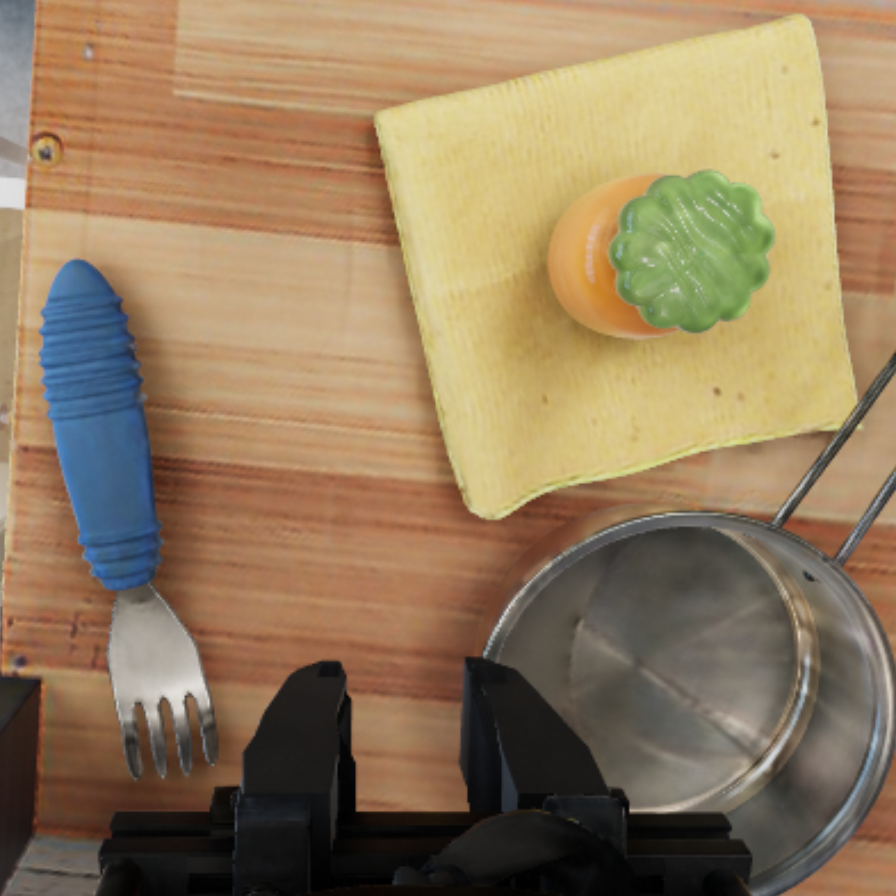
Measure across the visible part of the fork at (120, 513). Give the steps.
Real size ≈ 12.5 cm
Edges: (67, 262), (164, 722)
Size in the image = √((164 - 67)² + (722 - 262)²) = 470 px
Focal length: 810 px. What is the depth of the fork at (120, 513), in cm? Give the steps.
Distance from the camera = focal length · real size / size in the image = 810 · 12.5 / 470 = 21.5 cm
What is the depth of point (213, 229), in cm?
20.5
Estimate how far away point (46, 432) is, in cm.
21.1
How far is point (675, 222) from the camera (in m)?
0.153
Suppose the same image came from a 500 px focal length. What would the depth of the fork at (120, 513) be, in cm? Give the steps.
Distance from the camera = focal length · real size / size in the image = 500 · 12.5 / 470 = 13.3 cm
